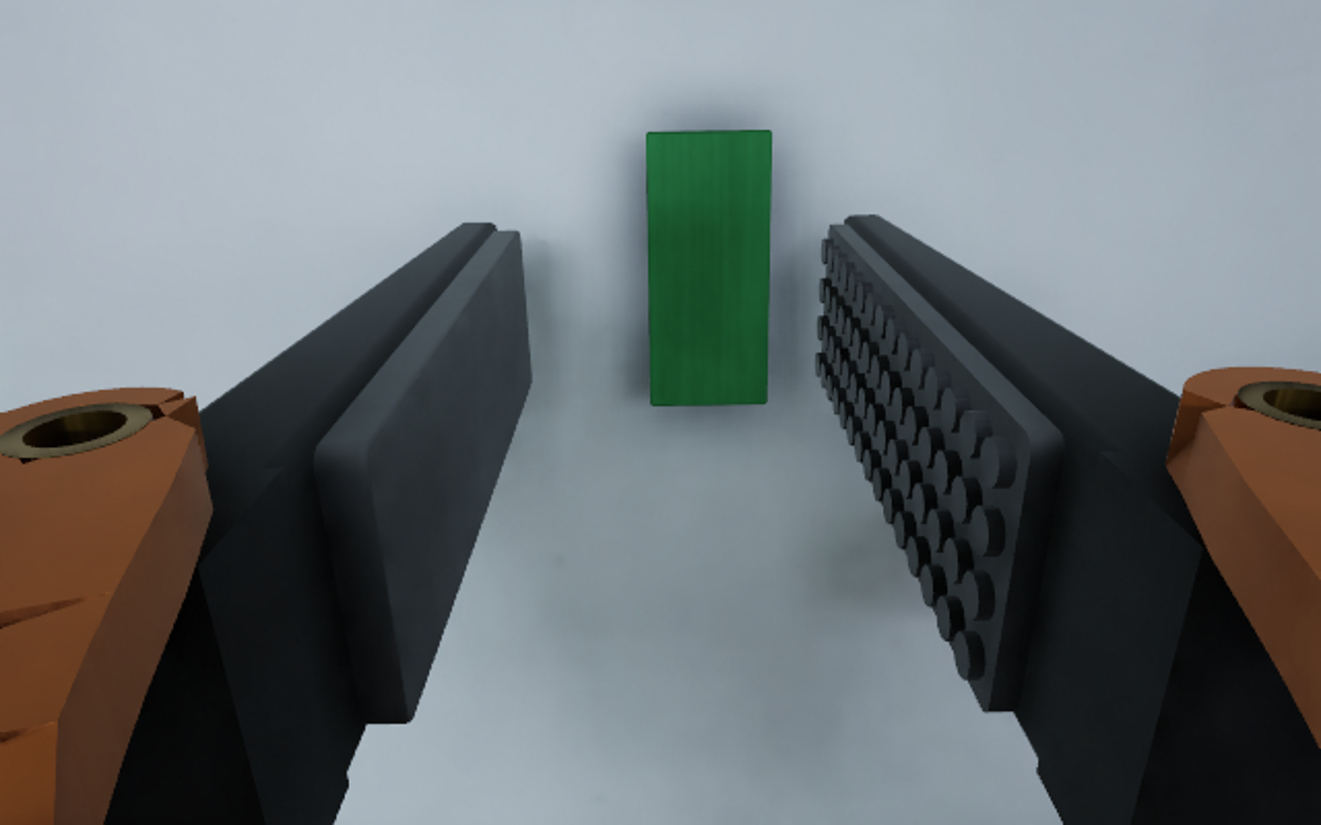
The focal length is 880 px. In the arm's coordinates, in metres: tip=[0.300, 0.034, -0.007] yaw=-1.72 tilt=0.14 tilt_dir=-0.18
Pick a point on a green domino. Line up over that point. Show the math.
Green domino: pixel (700, 267)
Going straight down, the gripper lands at: (667, 281)
Error right in the image ≈ 0.005 m
Error up in the image ≈ 0.002 m
Image right, in the arm's axes = (cos(yaw), sin(yaw)) = (cos(-1.72), sin(-1.72)) = (-0.149, -0.989)
Image up, in the arm's axes = (-sin(yaw), cos(yaw)) = (0.989, -0.149)
Move = error right × image right + error up × image up = 0.005 × (-0.149, -0.989) + 0.002 × (0.989, -0.149) = (0.001, -0.005) m
Goal = tip + move = (0.300, 0.034) + (0.001, -0.005) = (0.301, 0.029) m
Length of the move = √(0.001² + (-0.005)²) = 0.005 m
Lined up before moving (within 0.02 m)? 0.005 < 0.02, so yes
